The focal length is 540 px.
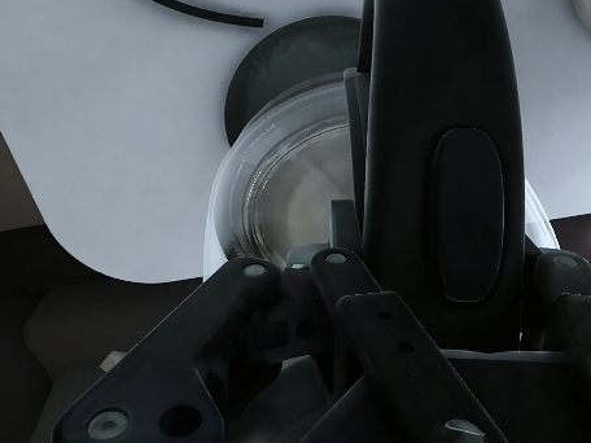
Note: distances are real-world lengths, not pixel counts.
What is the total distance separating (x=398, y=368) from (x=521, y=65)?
1.154ft

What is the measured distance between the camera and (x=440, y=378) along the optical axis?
7.9 cm

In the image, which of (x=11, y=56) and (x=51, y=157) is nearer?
(x=11, y=56)

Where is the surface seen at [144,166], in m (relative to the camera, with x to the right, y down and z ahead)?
(-0.114, -0.042, 0.405)

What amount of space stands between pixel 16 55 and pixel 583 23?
384 mm

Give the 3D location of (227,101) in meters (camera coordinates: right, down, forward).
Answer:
(-0.046, -0.082, 0.364)

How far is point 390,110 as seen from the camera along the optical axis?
0.128m

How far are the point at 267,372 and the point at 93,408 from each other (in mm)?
48

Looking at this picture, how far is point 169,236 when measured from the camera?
0.442m

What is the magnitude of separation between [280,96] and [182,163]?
149 mm

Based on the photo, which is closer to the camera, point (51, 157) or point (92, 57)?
point (92, 57)

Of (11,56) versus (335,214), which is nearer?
(335,214)

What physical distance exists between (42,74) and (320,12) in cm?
19.3

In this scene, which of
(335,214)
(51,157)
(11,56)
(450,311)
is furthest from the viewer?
(51,157)

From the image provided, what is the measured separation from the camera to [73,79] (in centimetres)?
36.6

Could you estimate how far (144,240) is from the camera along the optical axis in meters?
0.443

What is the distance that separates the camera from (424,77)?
5.04 inches

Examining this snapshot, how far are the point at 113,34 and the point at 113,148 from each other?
84 millimetres

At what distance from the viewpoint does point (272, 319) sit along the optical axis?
117mm

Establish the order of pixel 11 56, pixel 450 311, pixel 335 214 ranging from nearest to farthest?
pixel 450 311 < pixel 335 214 < pixel 11 56

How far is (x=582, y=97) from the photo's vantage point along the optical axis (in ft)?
1.276

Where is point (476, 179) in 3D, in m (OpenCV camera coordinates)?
(0.039, -0.009, 0.116)

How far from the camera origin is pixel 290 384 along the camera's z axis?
6.05 inches
